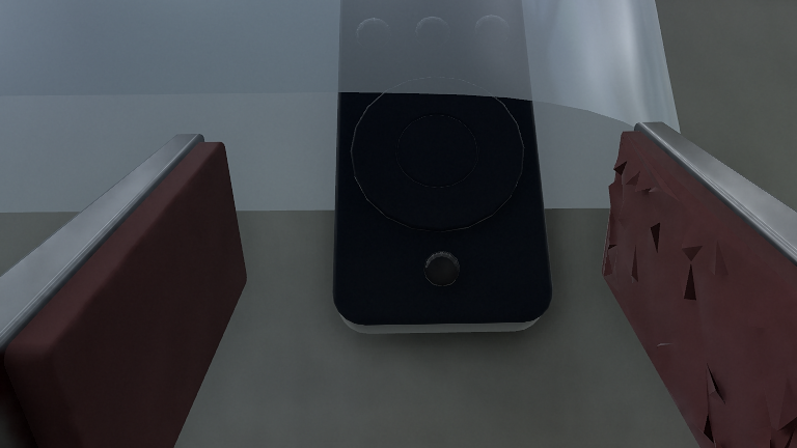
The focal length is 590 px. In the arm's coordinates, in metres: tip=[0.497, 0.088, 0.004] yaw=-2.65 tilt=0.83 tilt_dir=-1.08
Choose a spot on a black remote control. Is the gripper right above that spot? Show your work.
Black remote control: at (470, 166)
Going straight down, the gripper lands at: (417, 255)
Error right in the picture ≈ 0.010 m
Error up in the picture ≈ 0.016 m
Picture right, in the arm's axes = (cos(yaw), sin(yaw)) = (cos(-2.65), sin(-2.65)) = (-0.882, -0.472)
Picture up, in the arm's axes = (-sin(yaw), cos(yaw)) = (0.472, -0.882)
Move = error right * picture right + error up * picture up = 0.010 * (-0.882, -0.472) + 0.016 * (0.472, -0.882) = (-0.001, -0.019) m
Goal = tip + move = (0.497, 0.088) + (-0.001, -0.019) = (0.496, 0.069) m
Length of the move = sqrt((-0.001)^2 + (-0.019)^2) = 0.019 m
Lined up (within 0.02 m)? 0.019 < 0.02, so yes
